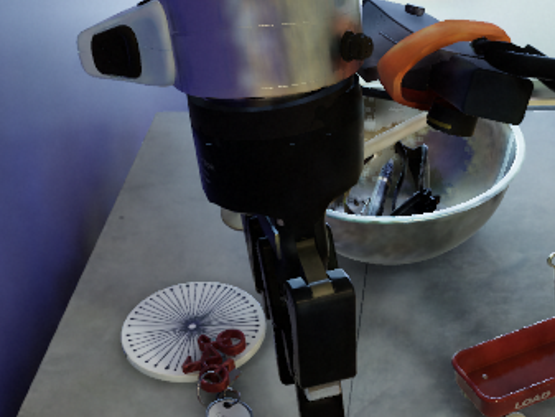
line length the red bicycle key fob at (213, 365) to the surface at (476, 297) - 20 centimeters
depth at the red wagon at (542, 351) - 70 centimeters
straight-line distance the red wagon at (542, 351) to the white key tag at (229, 411) - 21 centimeters
camera depth of the surface at (448, 94) - 47 centimeters
depth reading for the white key tag at (229, 411) - 71 centimeters
